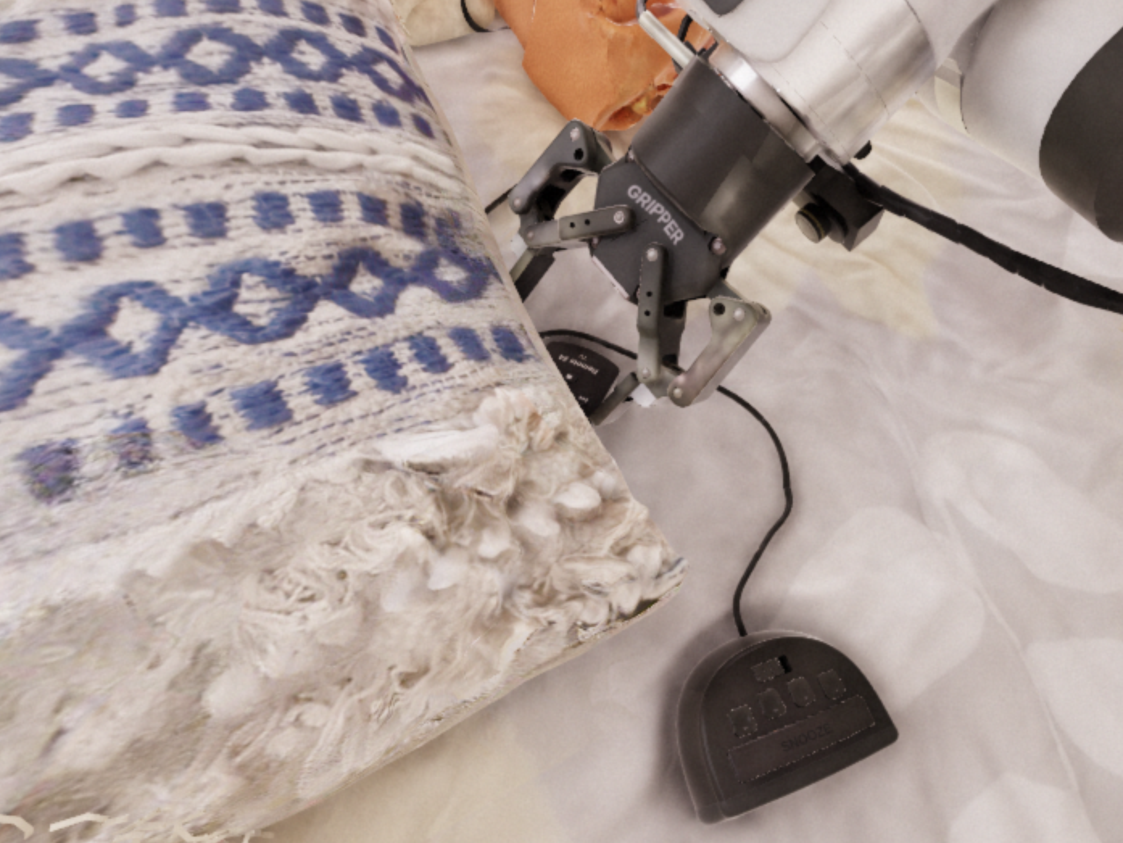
> Would you mind estimating how wide the black electronic gadget near (804, 706) is?
about 9.4 centimeters
> Find the distance between the black electronic gadget near (804, 706) and the camera.
about 25.9 centimeters
